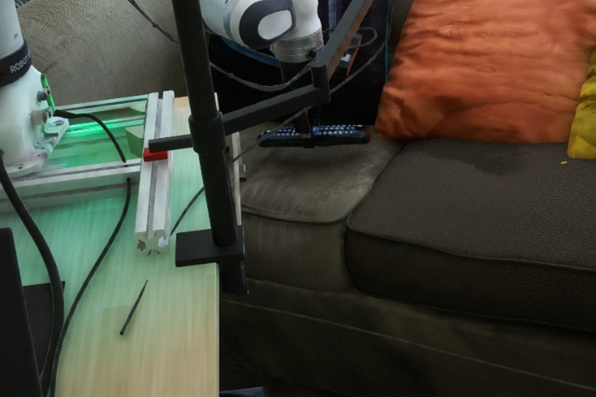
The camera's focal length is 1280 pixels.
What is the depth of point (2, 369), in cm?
125.8
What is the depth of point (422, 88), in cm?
234.0
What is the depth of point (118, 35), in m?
2.567
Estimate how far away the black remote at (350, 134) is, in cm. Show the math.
True size: about 10.2 cm
Edge pixels: (314, 136), (371, 134)
Size in the image = sqrt((371 - 314)^2 + (136 - 134)^2) = 57 px
Distance from the camera = focal length * true size / size in the image = 1280 * 10.2 / 57 = 229.1 cm
